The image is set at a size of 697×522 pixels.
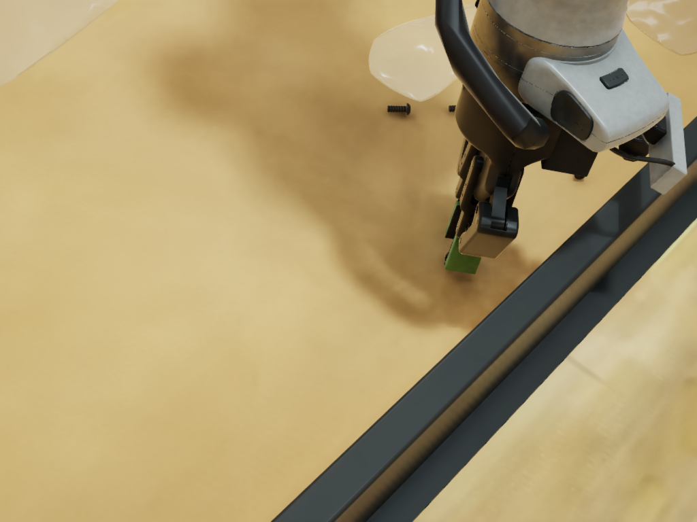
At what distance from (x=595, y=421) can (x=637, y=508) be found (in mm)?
66

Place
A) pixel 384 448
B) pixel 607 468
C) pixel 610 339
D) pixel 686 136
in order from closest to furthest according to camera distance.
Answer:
pixel 384 448
pixel 607 468
pixel 610 339
pixel 686 136

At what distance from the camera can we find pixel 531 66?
2.388 ft

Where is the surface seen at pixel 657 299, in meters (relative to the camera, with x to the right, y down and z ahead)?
(0.224, 0.028, 0.883)

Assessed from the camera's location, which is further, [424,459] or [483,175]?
[483,175]

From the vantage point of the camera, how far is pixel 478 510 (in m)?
0.732

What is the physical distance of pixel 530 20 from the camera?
71.3cm

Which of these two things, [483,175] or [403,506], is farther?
[483,175]

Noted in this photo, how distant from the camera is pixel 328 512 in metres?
0.643

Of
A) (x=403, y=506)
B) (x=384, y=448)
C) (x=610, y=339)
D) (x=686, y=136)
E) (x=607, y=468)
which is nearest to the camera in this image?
(x=384, y=448)

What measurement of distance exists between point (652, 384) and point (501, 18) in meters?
0.274

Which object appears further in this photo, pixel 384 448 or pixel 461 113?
pixel 461 113

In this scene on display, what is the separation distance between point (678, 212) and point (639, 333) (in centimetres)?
13.9

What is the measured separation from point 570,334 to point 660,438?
9.3cm

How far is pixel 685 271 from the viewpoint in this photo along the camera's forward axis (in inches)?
35.75

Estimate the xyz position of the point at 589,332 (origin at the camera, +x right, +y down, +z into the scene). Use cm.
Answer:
(16.7, 4.9, 84.5)

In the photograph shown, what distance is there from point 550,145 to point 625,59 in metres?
0.077

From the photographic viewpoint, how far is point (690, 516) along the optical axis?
0.758 meters

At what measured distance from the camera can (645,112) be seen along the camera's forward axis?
2.407 feet

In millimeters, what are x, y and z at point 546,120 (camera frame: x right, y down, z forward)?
(125, -89, 771)

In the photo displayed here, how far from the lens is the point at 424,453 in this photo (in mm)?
730

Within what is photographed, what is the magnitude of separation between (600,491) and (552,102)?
24.2 cm

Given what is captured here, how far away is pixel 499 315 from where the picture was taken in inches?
29.96
